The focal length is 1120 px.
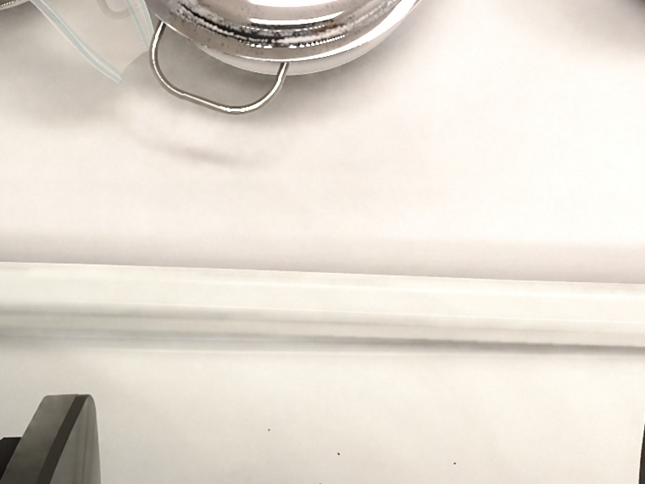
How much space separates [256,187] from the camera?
332 millimetres

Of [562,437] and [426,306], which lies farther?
[562,437]

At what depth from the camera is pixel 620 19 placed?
338 millimetres

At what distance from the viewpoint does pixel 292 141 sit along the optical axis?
33.4 centimetres

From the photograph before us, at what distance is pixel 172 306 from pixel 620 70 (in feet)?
0.499

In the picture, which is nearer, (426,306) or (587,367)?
(426,306)

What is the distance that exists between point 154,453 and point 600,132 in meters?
0.161

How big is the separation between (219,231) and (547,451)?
0.113 meters

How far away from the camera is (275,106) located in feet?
1.100

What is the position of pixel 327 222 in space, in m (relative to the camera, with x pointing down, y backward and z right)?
(-0.006, -0.331, 0.002)

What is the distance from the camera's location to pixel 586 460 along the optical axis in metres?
0.319

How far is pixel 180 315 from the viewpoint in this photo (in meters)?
0.298

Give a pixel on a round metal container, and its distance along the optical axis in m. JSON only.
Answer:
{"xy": [278, 79], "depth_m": 0.295}

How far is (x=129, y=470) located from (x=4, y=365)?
47 millimetres

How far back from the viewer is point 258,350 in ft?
1.059

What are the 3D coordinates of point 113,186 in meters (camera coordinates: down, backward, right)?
(-0.017, -0.332, -0.062)

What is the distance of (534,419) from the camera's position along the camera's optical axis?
1.050ft
